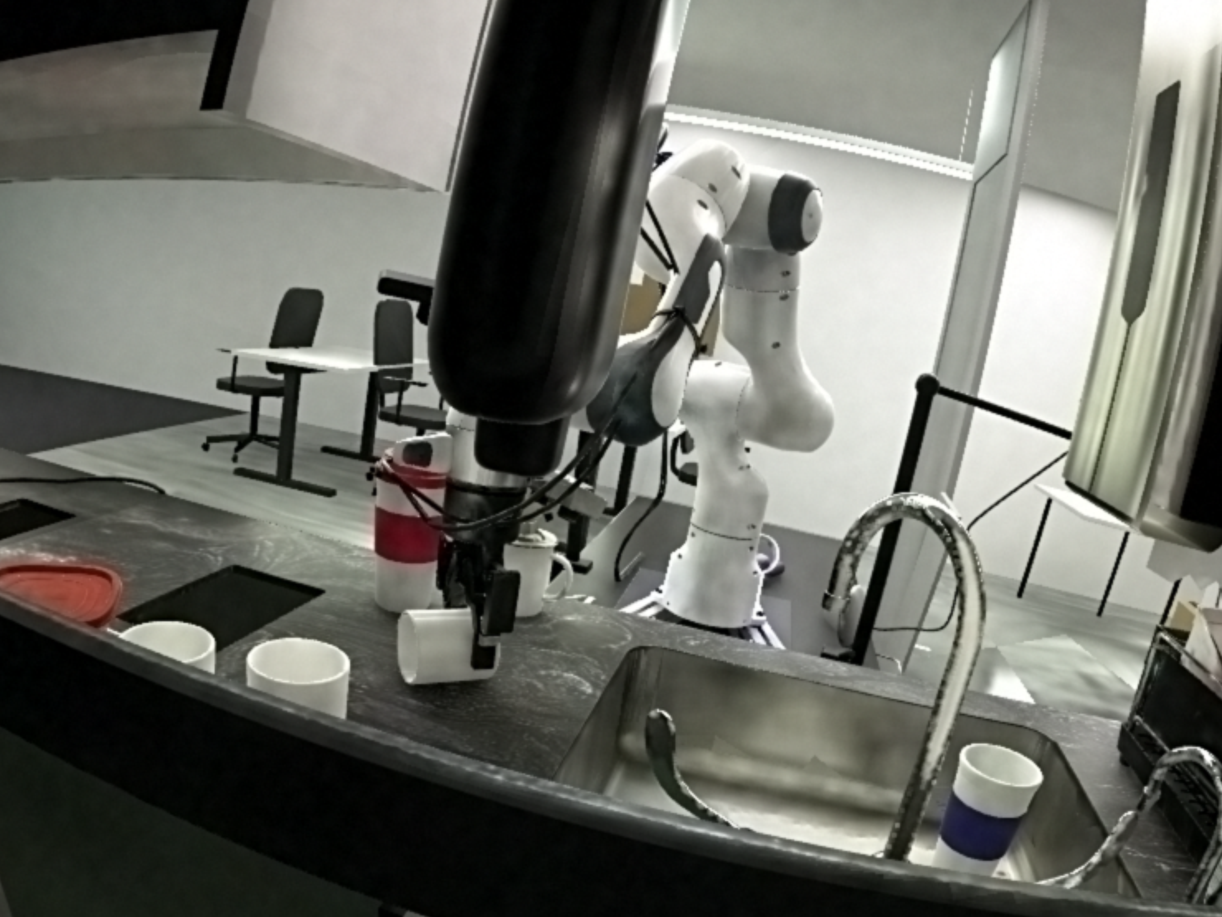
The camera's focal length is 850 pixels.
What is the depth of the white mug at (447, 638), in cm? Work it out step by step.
Actual size ~ 6.8 cm
Opposite edges: (446, 610), (449, 682)
Apparent size = sqrt((449 - 446)**2 + (682 - 610)**2) = 72 px
Depth = focal length * actual size / apparent size = 850 * 6.8 / 72 = 80.3 cm
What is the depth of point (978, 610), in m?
0.477
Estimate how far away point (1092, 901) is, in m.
0.442
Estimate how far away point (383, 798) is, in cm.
45.9
